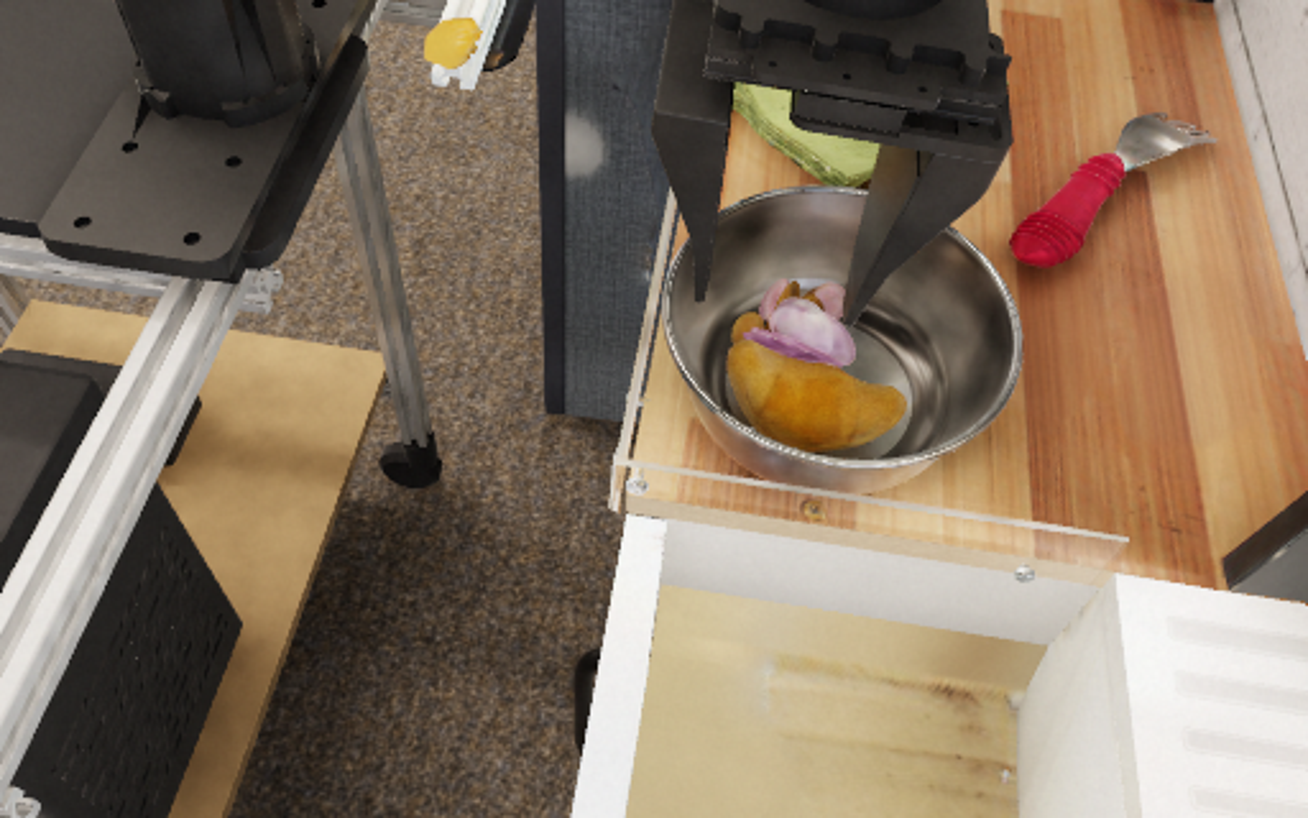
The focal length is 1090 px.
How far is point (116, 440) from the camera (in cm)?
37.3
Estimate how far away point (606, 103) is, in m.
0.750
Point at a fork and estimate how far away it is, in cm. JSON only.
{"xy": [1061, 236], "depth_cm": 42.9}
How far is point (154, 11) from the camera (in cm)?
38.2
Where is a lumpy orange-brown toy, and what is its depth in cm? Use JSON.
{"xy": [777, 397], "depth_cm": 35.7}
